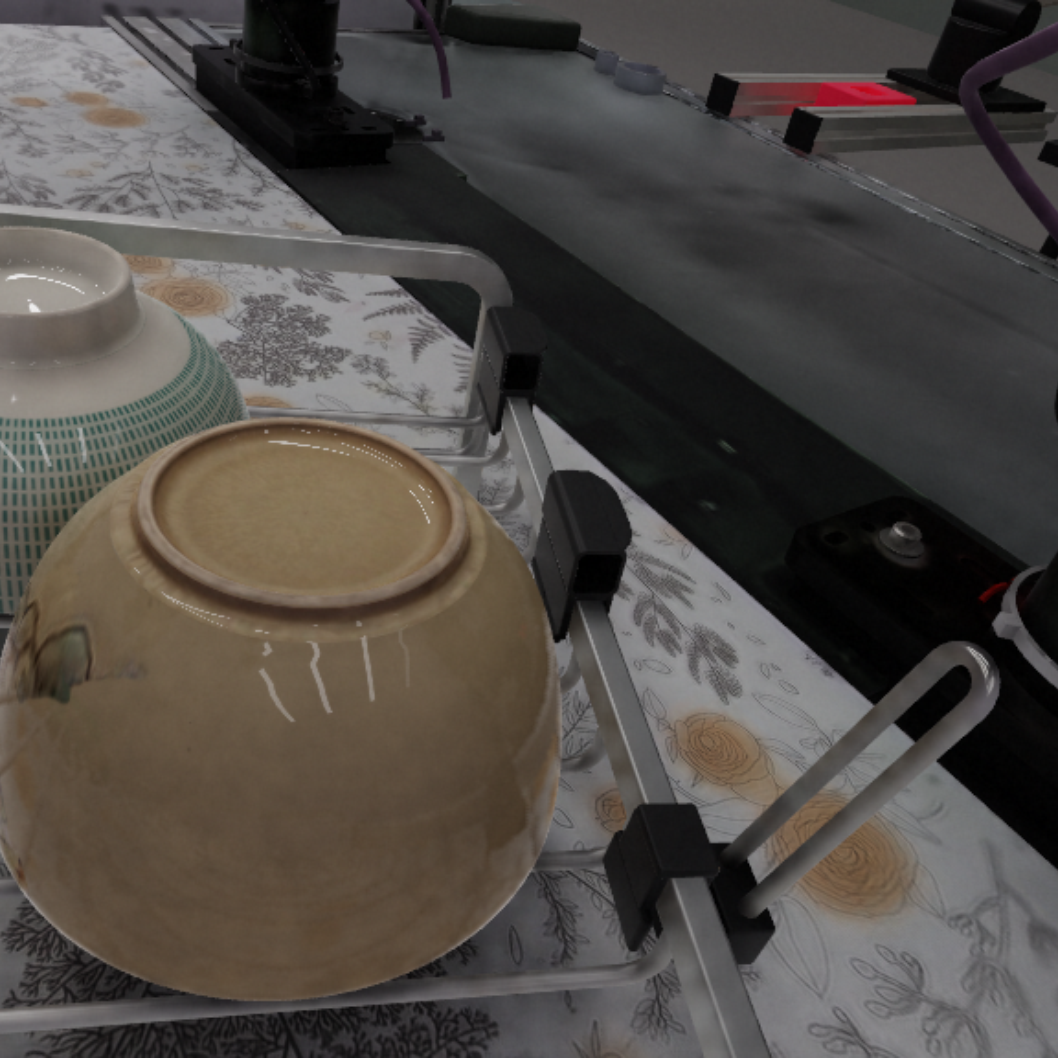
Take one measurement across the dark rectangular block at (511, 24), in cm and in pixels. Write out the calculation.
Physical size ≈ 14.2 cm
Edge pixels: (444, 19), (580, 30)
Size in pixels = sqrt((580 - 444)^2 + (30 - 19)^2) = 136 px
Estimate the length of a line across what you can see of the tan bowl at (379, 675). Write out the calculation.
Physical size ≈ 10.4 cm
Edge pixels: (274, 417), (274, 1001)
Size in pixels = 1001 - 417 = 584 px
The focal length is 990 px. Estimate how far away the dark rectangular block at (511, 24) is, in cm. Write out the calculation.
Depth = focal length * physical size / size in pixels = 990 * 14.2 / 136 = 103.4 cm
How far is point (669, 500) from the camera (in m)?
0.394
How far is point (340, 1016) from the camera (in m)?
0.212
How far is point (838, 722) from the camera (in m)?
0.305
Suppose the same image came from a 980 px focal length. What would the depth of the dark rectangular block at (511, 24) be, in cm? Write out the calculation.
Depth = focal length * physical size / size in pixels = 980 * 14.2 / 136 = 102.3 cm
